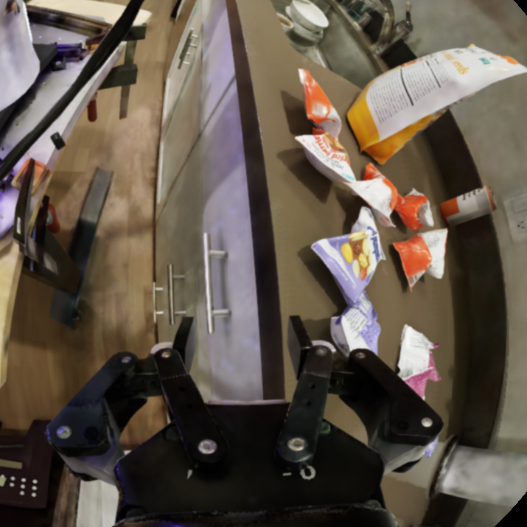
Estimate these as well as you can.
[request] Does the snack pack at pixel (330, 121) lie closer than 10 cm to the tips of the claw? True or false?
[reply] False.
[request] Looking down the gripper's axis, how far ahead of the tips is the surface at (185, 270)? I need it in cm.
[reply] Approx. 36.9 cm.
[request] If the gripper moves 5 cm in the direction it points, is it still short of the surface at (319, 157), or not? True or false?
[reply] True.
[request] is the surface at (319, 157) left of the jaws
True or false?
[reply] False.
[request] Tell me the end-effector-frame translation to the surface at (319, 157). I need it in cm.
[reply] 7.9 cm to the right, 11.8 cm up, 10.2 cm forward.
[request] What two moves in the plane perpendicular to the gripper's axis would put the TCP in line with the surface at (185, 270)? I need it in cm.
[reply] 10.4 cm to the left, 8.1 cm down.
